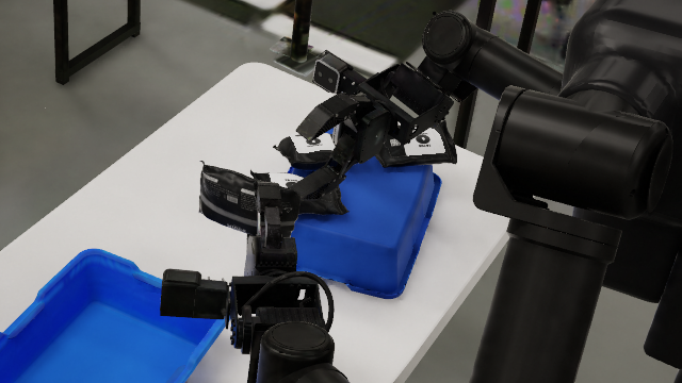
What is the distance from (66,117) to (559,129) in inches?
100.58

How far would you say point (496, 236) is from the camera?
6.815 feet

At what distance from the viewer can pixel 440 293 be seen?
196.0 cm

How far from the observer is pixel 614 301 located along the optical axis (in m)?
3.151

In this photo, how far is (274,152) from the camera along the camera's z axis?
2182 millimetres

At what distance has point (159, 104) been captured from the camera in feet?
11.667

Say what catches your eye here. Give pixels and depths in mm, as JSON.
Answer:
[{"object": "black packet", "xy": [230, 210], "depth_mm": 1618}]

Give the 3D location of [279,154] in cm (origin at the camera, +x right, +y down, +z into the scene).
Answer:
(-10.1, -6.1, 217.9)

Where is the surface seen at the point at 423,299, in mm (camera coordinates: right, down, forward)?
(122, 159, 1945)

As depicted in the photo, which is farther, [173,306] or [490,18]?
[490,18]

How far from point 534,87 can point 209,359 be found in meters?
0.571

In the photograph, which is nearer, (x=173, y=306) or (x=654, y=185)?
(x=654, y=185)

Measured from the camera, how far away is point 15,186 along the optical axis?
3.223m

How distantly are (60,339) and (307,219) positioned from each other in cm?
39.4

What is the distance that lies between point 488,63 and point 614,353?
1.442 m

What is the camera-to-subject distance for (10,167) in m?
3.278

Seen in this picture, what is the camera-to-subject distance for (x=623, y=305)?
123.76 inches
